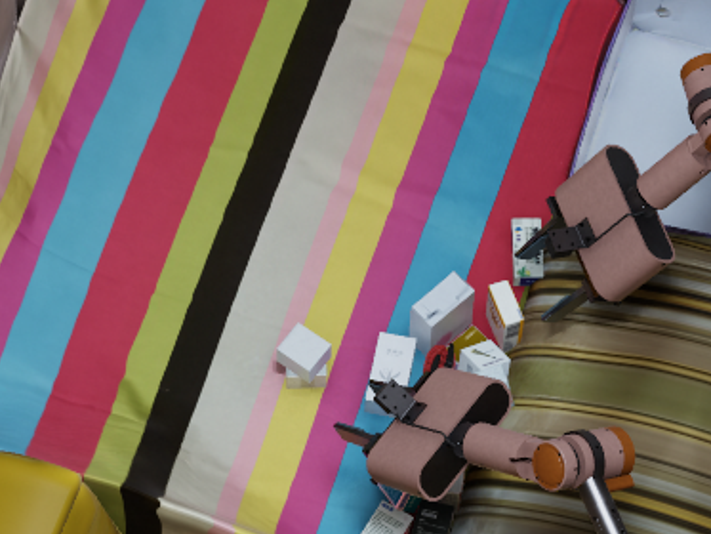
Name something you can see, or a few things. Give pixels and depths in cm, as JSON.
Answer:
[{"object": "white cube box", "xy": [292, 355], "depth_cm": 422.8}, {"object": "white rectangular pack", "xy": [509, 328], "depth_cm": 425.2}, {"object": "white medicine box", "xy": [384, 525], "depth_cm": 416.8}, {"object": "black box", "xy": [437, 529], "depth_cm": 417.2}]

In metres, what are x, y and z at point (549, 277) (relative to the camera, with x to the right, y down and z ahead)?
(0.213, 0.012, 4.315)

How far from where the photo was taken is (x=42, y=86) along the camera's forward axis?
4340 mm

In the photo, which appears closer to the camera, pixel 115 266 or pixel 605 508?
pixel 605 508

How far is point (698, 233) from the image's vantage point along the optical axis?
436.2cm

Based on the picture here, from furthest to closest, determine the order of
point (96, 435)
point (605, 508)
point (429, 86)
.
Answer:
point (429, 86)
point (96, 435)
point (605, 508)

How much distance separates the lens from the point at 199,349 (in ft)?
14.118

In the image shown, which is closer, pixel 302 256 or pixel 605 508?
pixel 605 508

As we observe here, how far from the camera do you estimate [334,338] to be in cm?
431.0

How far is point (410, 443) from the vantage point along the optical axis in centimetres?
398.5

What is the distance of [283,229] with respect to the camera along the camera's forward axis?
4.367 metres

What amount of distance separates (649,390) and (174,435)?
51.2cm

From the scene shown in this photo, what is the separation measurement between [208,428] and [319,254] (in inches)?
9.57

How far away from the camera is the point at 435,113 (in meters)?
4.436

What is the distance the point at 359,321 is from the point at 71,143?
37.9 centimetres

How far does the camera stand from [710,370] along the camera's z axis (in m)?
4.196

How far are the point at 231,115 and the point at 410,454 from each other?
61.9 centimetres

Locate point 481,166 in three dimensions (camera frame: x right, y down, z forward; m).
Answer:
(0.141, -0.112, 4.409)
